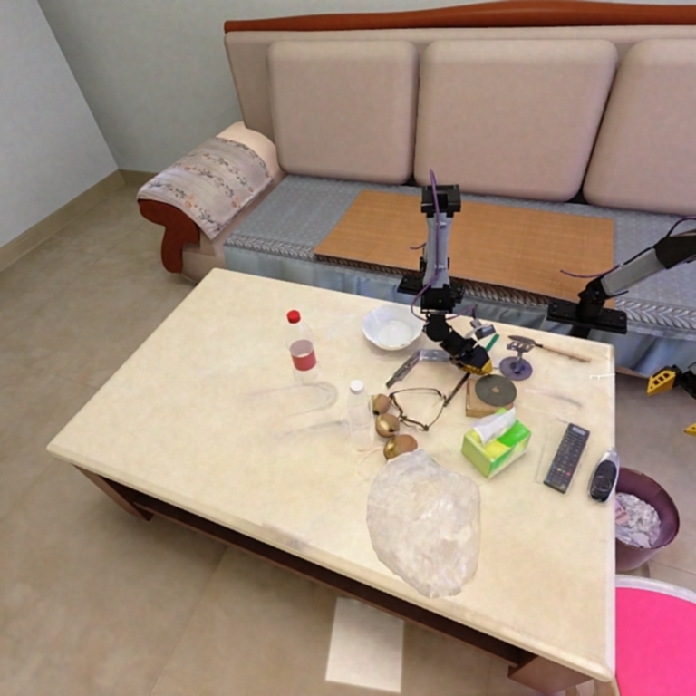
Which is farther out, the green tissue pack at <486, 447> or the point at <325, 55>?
the point at <325, 55>
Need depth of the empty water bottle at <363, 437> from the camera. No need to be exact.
101 centimeters
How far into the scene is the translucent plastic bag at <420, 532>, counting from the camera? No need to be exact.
84 centimeters
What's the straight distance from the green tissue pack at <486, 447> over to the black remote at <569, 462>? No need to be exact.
20 centimeters
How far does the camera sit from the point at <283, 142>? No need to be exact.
209 centimeters
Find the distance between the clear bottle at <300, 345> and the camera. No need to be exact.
107 centimeters
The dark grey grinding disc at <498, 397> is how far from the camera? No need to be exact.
107 centimeters
